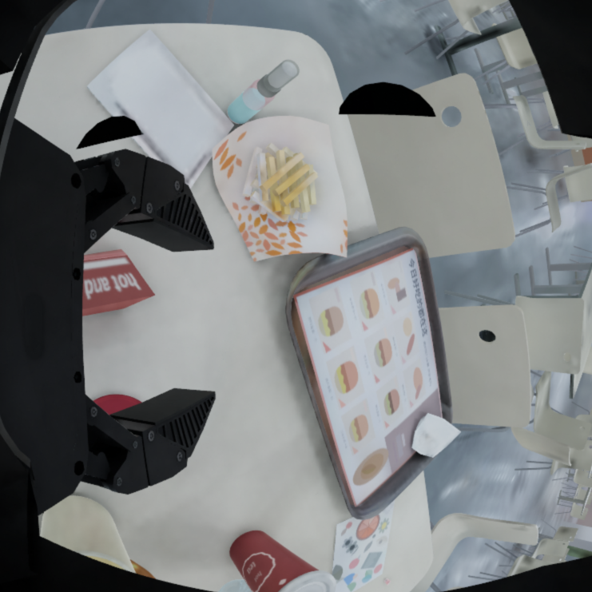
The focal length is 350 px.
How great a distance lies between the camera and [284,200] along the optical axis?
363 millimetres

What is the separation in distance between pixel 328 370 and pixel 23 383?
0.413 meters

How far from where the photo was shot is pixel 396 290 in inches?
20.66

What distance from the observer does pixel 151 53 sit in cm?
29.8

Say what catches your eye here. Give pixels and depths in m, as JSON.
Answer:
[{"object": "small bottle", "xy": [242, 105], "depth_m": 0.332}, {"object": "white paper napkins", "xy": [126, 82], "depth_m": 0.288}, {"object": "red paper cup", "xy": [249, 550], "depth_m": 0.345}]

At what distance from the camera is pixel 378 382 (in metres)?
0.503

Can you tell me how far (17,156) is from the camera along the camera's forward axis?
5.0 cm

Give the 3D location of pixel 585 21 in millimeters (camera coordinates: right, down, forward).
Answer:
(17, -16, 11)

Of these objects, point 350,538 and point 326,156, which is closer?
point 326,156

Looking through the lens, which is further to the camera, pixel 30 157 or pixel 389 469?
pixel 389 469

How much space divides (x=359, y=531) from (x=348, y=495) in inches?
4.05

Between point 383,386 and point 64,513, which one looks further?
point 383,386

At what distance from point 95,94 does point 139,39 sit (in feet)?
0.288

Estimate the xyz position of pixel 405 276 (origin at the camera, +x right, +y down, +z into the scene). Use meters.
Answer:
(0.175, -0.031, 0.537)

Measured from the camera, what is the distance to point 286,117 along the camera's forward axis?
381 millimetres

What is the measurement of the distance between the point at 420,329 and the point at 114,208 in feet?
1.774

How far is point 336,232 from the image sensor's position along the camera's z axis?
39.5 cm

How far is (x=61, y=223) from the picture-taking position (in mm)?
66
